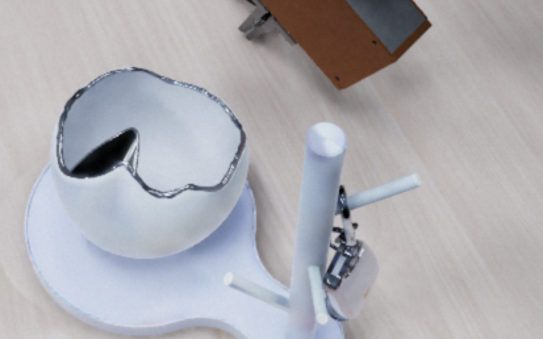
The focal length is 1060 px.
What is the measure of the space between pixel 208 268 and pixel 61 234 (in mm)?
109

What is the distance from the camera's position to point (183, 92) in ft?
2.491

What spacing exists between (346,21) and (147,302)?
23.6cm

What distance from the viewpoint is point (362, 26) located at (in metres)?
0.717

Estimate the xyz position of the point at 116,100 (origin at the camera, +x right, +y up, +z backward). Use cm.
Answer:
(-11.3, 5.0, -76.1)

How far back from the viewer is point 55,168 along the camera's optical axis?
27.05 inches

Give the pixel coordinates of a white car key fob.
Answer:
[349,263]

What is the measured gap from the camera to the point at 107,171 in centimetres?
65.8

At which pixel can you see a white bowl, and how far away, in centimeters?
(122,178), 65.6 centimeters

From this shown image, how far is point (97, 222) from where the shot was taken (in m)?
0.677

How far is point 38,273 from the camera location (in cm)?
73.1

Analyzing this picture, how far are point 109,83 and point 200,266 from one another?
0.144 meters

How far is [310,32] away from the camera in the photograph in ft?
2.506

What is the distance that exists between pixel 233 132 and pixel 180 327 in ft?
0.462

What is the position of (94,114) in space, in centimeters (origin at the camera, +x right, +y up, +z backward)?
(-12.8, 3.9, -75.7)

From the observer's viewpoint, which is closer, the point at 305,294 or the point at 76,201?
the point at 305,294

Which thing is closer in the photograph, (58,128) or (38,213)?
(58,128)

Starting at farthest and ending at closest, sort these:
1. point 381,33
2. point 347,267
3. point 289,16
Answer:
1. point 289,16
2. point 381,33
3. point 347,267

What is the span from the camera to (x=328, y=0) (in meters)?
0.723
